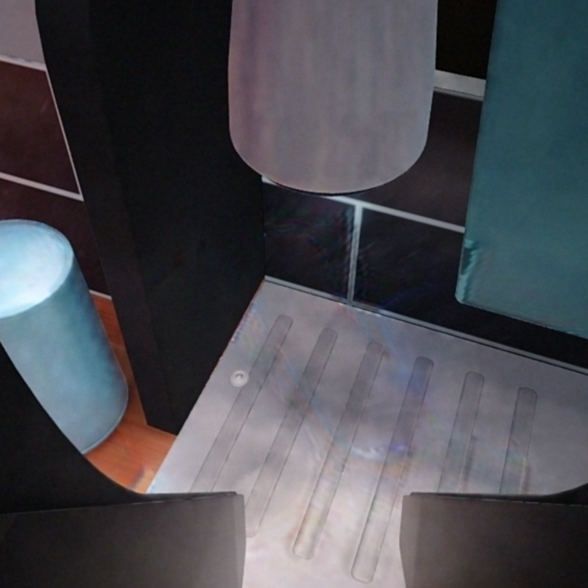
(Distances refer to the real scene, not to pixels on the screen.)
How far does the spot at (307, 128) sit from the spot at (533, 41)? Tell me briefly.
Answer: It comes to 57 millimetres.
What's the depth to the tap spout at pixel (304, 113)? Tell me briefly.
Answer: Somewhere near 101 millimetres.
Depth of the spot at (321, 119) from the viewer? Tell me briefly.
Answer: Roughly 101 millimetres.
Say which is nearer to the lens: the spot at (527, 145) or the spot at (453, 0). Tell me briefly.
Answer: The spot at (527, 145) is closer.
Tell me how far into the scene the spot at (156, 214) sits, measured from the camera. Tell me briefly.
Answer: Approximately 169 millimetres.
From where this photo was taken, how far away is the spot at (533, 41)? Tell me briefly.
Answer: Depth: 131 millimetres.
Could you estimate how far the spot at (307, 128) is from the camera? Tell me briefly.
Answer: 103 millimetres.
